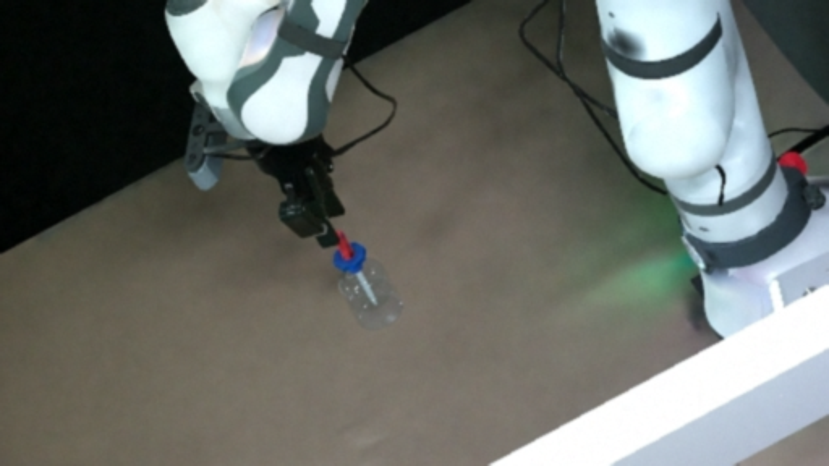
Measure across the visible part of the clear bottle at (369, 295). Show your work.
Actual size ≈ 5.5 cm
Edges: (348, 307), (393, 283)
Apparent size = sqrt((393 - 348)^2 + (307 - 283)^2) = 51 px
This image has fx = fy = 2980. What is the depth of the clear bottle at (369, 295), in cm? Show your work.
Depth = focal length * actual size / apparent size = 2980 * 5.5 / 51 = 321.4 cm
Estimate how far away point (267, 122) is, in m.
2.863
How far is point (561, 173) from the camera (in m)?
3.317
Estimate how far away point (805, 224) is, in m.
2.964
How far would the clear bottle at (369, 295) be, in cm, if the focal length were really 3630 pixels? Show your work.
Depth = focal length * actual size / apparent size = 3630 * 5.5 / 51 = 391.5 cm
